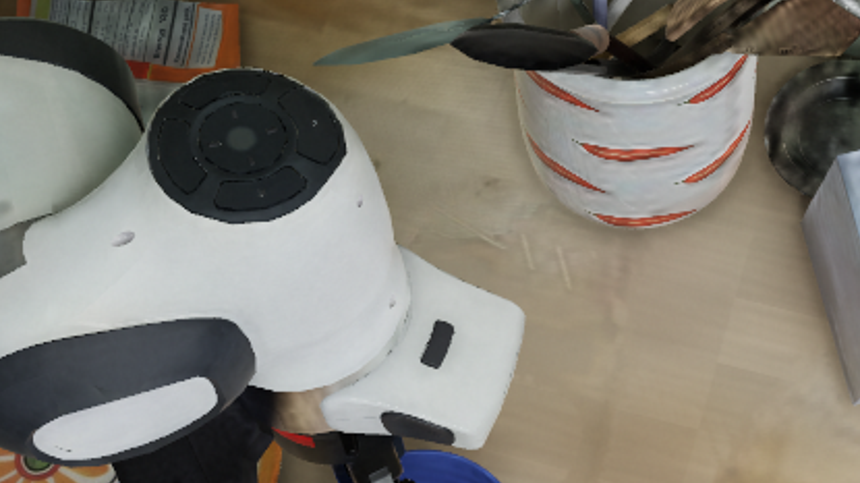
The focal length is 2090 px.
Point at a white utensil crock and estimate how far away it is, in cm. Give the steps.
Position in the image: (666, 125)
Endpoints: (528, 152), (748, 135)
Span in the image = √((748 - 528)² + (152 - 135)²) = 221 px
Physical span ≈ 12.5 cm
Distance = focal length × physical span / span in the image = 2090 × 12.5 / 221 = 118.2 cm
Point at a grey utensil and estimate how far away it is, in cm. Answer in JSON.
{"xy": [421, 34], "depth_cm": 102.3}
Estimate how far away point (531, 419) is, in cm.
115.6
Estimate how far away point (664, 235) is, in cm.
121.0
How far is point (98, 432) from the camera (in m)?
0.79
